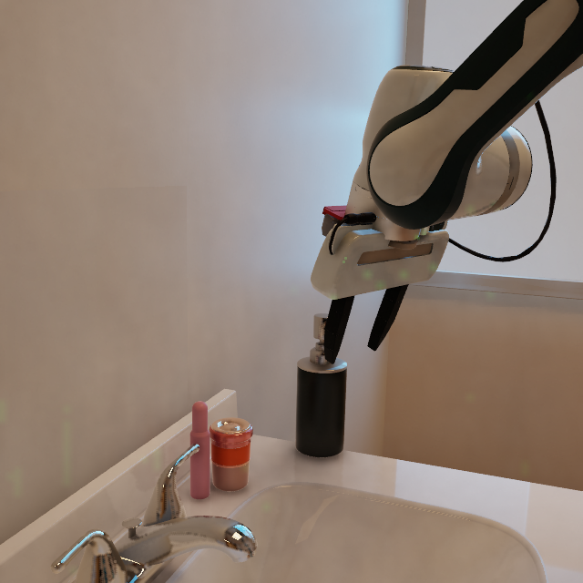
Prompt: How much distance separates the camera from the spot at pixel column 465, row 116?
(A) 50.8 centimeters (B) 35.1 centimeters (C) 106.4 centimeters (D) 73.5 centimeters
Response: A

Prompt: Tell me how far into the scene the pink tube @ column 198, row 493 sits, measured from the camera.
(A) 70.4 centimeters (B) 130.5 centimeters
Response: A

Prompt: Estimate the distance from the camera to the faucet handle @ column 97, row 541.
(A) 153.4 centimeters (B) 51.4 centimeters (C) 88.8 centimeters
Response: B

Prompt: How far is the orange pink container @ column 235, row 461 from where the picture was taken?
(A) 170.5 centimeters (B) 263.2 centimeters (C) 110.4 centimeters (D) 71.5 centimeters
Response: D

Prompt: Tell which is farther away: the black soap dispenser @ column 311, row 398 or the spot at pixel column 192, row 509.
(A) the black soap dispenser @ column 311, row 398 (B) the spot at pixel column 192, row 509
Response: A

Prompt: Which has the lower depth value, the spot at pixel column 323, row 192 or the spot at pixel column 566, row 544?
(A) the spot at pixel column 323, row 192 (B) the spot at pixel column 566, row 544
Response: B

